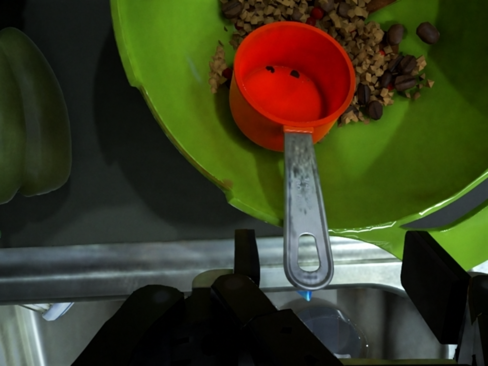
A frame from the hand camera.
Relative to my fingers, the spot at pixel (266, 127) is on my left.
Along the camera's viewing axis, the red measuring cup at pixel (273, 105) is 25.3 cm out.
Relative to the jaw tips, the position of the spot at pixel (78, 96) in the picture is higher.
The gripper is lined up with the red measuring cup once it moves 1.3 cm left and 4.2 cm up.
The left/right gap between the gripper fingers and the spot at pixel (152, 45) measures 7.3 cm left.
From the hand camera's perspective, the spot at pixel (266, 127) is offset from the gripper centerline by 3.5 cm up.
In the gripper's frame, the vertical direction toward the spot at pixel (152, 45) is up.
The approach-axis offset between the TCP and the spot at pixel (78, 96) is 12.4 cm.
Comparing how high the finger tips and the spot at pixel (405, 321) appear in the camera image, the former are higher.
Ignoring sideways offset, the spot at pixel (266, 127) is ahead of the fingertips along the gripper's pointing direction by 6.4 cm.
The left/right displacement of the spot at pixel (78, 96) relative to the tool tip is 12.8 cm left.
